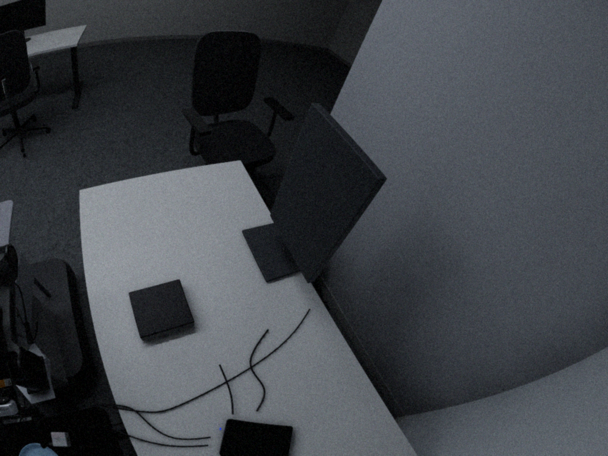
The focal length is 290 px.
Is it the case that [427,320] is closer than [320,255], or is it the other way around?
[320,255]

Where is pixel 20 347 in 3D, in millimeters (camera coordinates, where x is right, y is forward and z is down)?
(-642, 385, 271)

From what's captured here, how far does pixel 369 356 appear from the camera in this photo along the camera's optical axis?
1.573 metres

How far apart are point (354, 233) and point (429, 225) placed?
1.527ft

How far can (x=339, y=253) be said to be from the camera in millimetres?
1624

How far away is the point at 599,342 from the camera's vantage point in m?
0.522

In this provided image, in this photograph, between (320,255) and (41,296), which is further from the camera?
(41,296)

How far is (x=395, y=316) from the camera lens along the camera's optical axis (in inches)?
52.99

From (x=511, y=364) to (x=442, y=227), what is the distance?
63.2cm

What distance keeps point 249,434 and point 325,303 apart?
1240 millimetres

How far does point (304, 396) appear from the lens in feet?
2.351

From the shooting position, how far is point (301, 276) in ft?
3.165

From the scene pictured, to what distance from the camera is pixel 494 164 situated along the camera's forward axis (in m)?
0.801

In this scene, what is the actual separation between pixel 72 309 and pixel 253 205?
106.7 centimetres

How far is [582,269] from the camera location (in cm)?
58.5

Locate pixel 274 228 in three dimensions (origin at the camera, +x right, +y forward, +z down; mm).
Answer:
(-108, 1036, 3)

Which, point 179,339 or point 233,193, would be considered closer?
point 179,339
